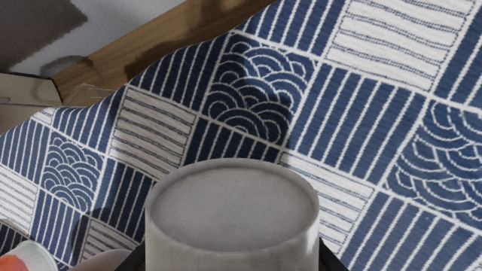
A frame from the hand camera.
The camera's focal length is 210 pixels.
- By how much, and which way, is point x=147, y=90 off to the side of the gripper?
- 8.2 cm left.
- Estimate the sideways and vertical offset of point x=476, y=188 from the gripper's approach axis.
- 16.3 cm right / 1.3 cm down.
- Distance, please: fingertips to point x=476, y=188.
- 17.1 cm.
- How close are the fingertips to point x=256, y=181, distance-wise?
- 3.2 cm.
